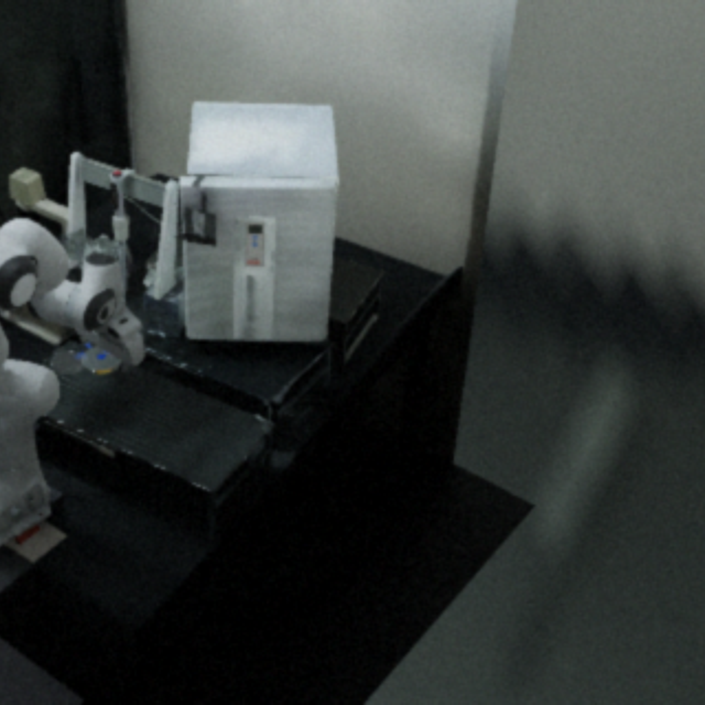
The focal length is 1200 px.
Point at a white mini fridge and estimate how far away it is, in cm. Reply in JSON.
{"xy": [278, 291], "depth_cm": 282.2}
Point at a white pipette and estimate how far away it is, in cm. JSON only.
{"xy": [120, 179], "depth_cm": 280.9}
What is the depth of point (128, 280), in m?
3.149
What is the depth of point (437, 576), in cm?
355.2
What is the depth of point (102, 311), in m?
2.599
